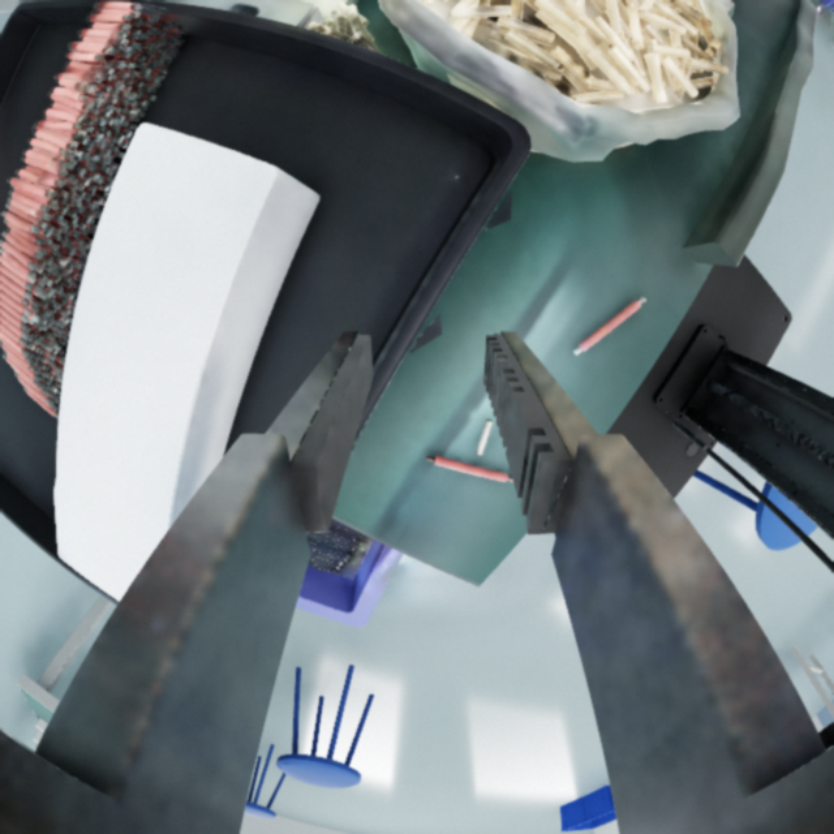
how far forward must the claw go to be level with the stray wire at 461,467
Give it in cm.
10.0 cm.

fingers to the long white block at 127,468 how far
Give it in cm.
13.4 cm.

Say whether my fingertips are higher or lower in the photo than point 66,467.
Higher.

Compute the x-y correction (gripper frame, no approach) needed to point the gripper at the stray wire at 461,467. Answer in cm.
Right: 2.0 cm; down: 10.0 cm.

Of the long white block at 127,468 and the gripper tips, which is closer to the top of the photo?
The gripper tips.

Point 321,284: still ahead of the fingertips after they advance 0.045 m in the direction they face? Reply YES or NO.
YES.

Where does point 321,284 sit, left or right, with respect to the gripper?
Left.

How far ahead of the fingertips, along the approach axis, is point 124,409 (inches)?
0.8 in.

